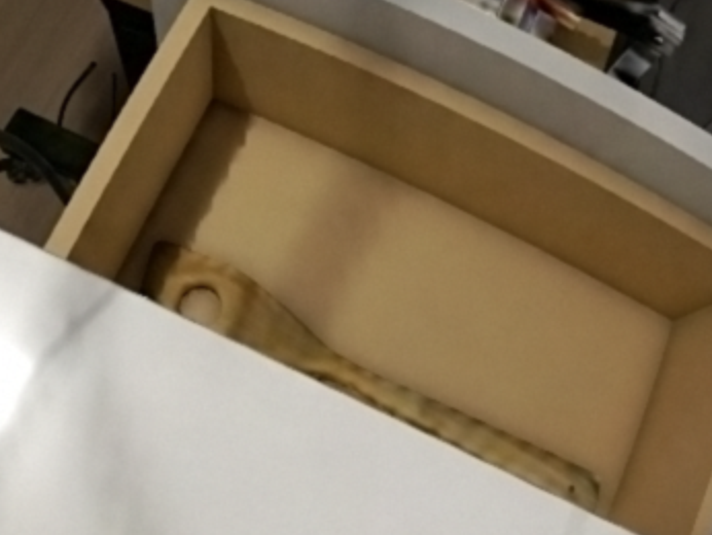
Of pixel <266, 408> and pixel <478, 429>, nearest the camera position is pixel <266, 408>.
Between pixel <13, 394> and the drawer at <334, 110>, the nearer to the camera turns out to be pixel <13, 394>.
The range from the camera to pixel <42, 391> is 23.1 cm.
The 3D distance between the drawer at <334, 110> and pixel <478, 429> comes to 19.8 cm.
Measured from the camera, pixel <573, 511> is 24.9 cm away.
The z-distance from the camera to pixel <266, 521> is 23.2 cm.
